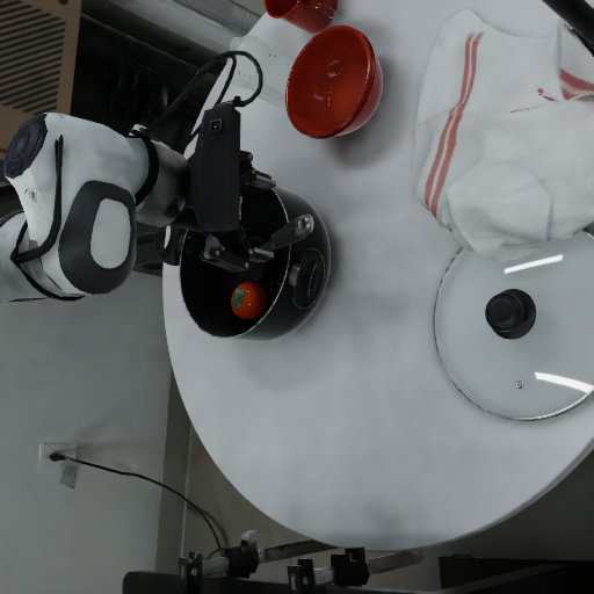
Relative to the camera, the red tomato at pixel (253, 295) sits at a depth of one thousand two hundred twenty-one millimetres.
From the camera's viewpoint, the closer of point (482, 255) and the red bowl at pixel (326, 99) is point (482, 255).
Along the viewing axis, point (20, 516) lies beyond point (311, 342) by eight hundred ninety-five millimetres.
From the viewpoint of this photo, the white towel at pixel (534, 109) is nine hundred thirty millimetres away.
The estimated distance from the white towel at pixel (534, 109) to the red tomato at pixel (253, 295) is five hundred three millimetres.
The distance of point (560, 173) from the red bowl at pixel (326, 99) is about four hundred thirty-nine millimetres.
Looking through the camera, point (404, 357) is about one thousand fifty-nine millimetres away.
